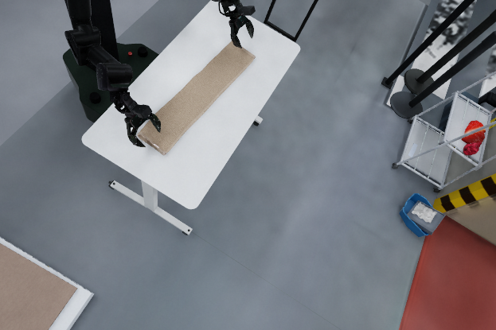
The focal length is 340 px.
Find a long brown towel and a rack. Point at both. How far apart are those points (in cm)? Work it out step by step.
Long brown towel: at (233, 60), depth ≈ 181.9 cm
Rack: at (435, 148), depth ≈ 239.1 cm
Gap in the image plane ≈ 149.7 cm
Depth gap = 239.1 - 181.9 = 57.2 cm
Total distance = √(gap in the image plane² + depth gap²) = √(149.7² + 57.2²) = 160.3 cm
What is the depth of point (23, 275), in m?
1.823
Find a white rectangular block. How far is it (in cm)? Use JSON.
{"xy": [74, 305], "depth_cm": 183.3}
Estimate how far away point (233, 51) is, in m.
1.841
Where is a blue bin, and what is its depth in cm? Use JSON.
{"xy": [404, 213], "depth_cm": 251.8}
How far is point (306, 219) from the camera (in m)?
2.423
